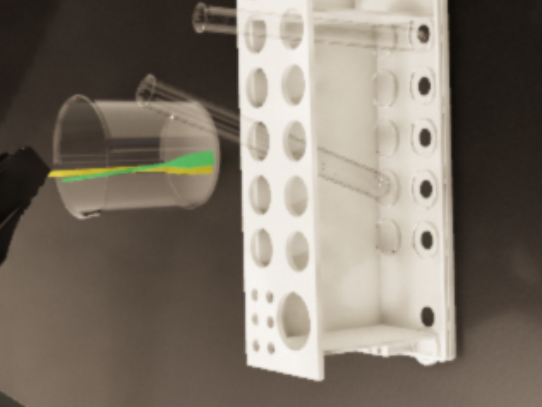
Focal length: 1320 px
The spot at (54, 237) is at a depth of 120.4 centimetres.
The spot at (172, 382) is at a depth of 104.1 centimetres.
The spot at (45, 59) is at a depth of 119.8 centimetres.
